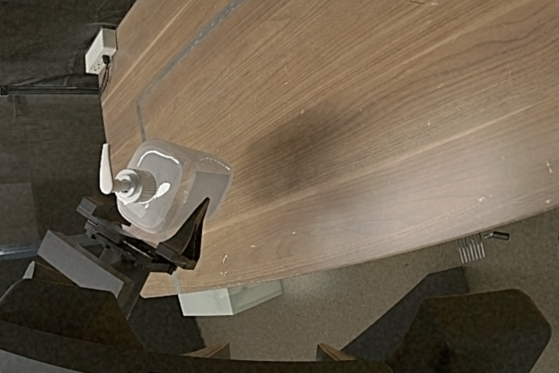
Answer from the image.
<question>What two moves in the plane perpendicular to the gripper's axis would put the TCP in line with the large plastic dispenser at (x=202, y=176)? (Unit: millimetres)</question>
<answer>left: 81, down: 25</answer>
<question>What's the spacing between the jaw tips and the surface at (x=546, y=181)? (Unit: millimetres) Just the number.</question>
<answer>336</answer>
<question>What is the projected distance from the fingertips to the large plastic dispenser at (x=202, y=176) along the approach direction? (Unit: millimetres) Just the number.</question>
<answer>247</answer>
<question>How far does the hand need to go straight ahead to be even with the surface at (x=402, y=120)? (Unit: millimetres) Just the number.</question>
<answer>310</answer>
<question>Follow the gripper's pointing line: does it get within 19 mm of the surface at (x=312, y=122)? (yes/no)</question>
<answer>no</answer>
